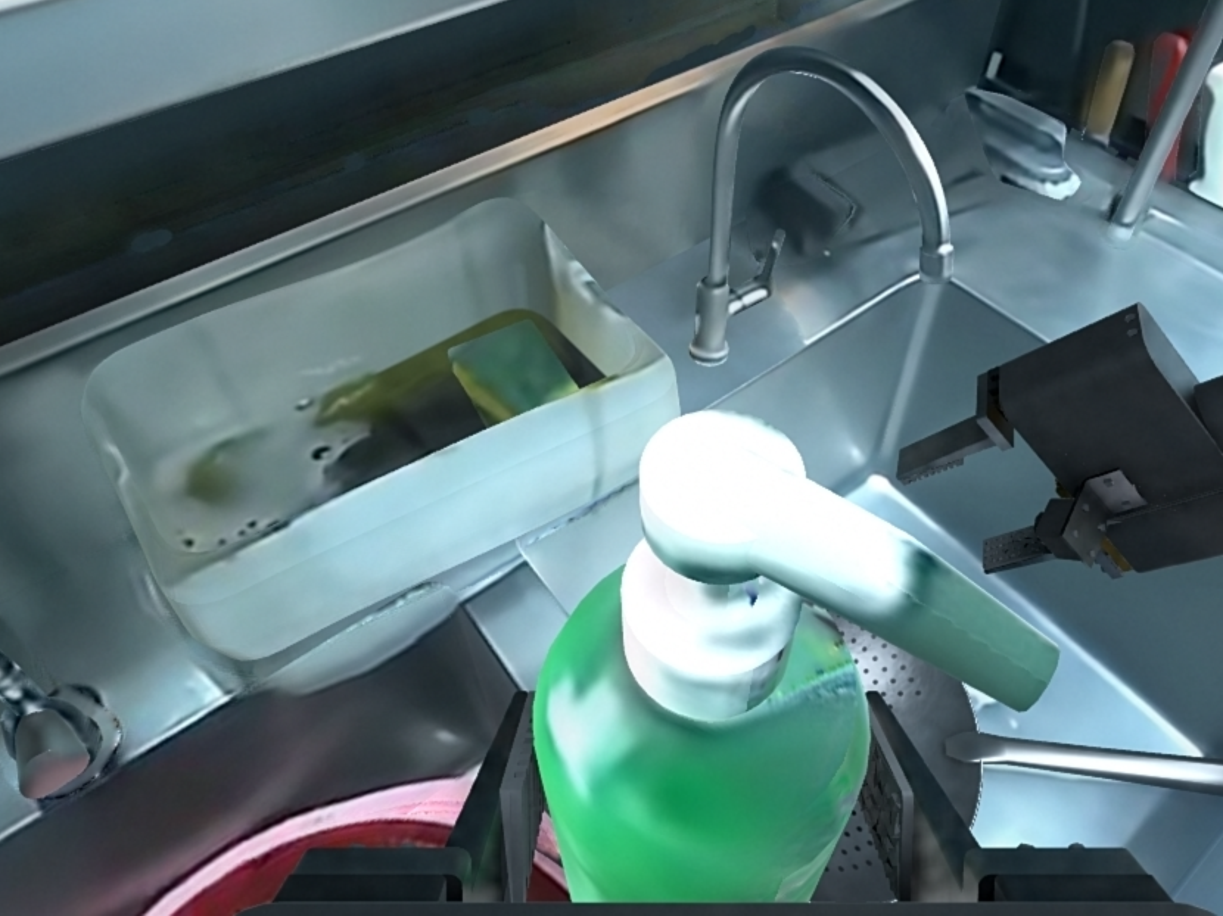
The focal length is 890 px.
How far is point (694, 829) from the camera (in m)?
0.155
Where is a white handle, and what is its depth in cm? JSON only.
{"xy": [1210, 175], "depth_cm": 84.0}
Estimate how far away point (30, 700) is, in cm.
48.2
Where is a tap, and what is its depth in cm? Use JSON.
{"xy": [831, 71], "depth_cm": 50.2}
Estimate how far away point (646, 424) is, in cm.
56.5
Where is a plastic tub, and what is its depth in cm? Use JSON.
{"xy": [264, 420], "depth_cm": 62.7}
